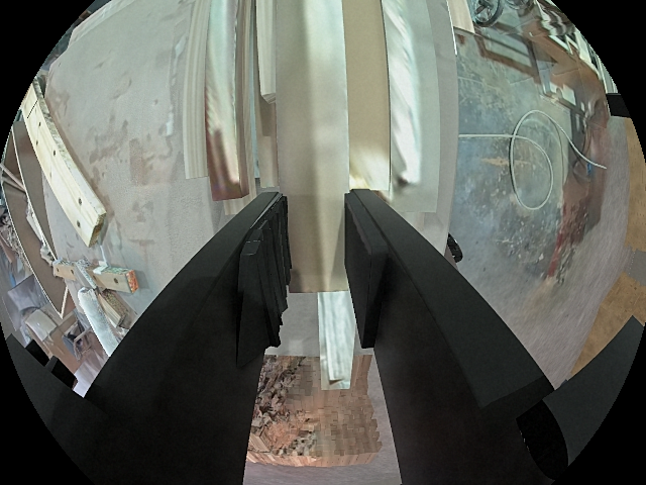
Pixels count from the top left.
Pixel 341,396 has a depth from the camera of 1061 mm.
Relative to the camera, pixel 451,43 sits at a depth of 143 mm.
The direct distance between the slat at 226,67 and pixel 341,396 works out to 1362 mm.
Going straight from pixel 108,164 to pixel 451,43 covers 399 mm.
